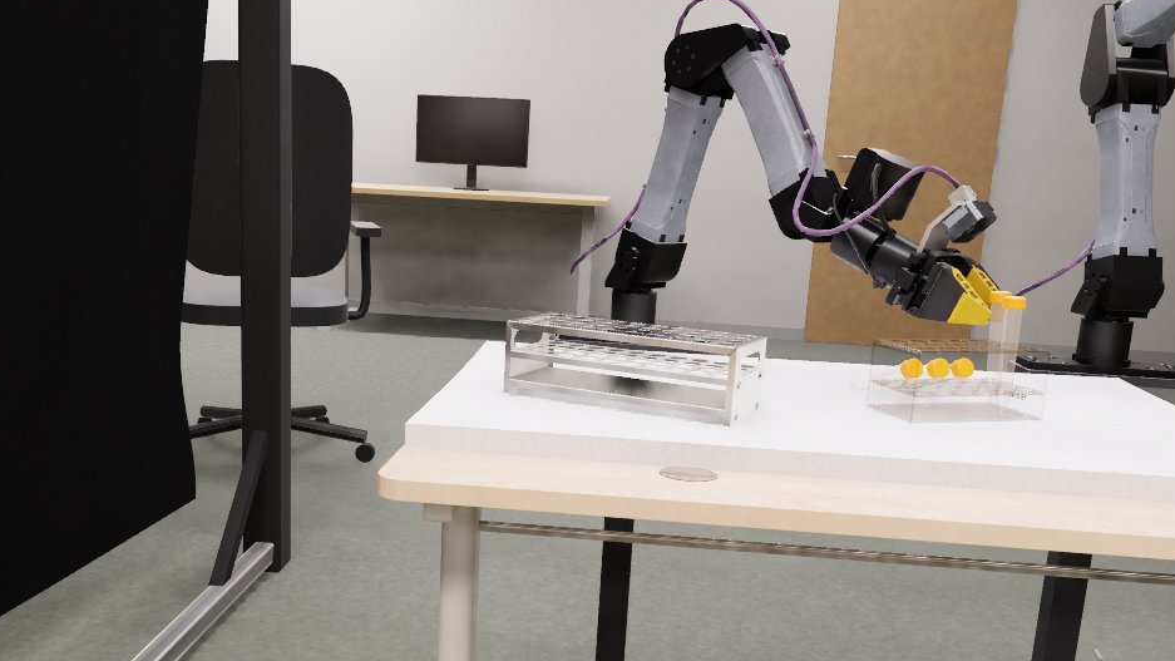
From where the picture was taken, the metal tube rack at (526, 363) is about 116.3 cm away.
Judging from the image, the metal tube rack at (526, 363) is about 25.8 cm long.
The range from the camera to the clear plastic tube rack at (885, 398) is 110.3 cm.
